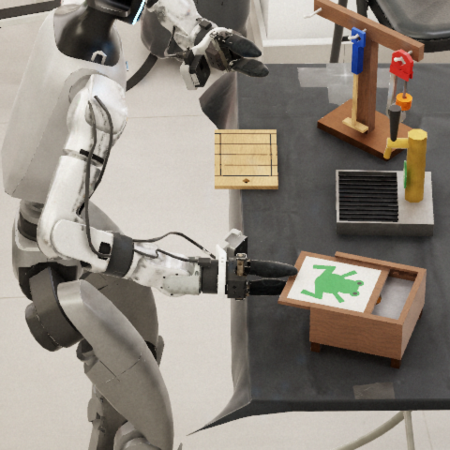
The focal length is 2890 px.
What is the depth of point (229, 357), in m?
5.58
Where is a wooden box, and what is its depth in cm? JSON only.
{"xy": [390, 314], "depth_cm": 438.3}
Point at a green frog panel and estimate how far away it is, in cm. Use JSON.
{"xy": [327, 278], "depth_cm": 442.5}
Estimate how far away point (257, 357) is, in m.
4.40
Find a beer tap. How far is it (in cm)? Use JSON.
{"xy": [421, 194], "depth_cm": 468.2}
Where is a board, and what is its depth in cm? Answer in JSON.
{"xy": [257, 159], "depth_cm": 479.5}
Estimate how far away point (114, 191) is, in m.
6.00
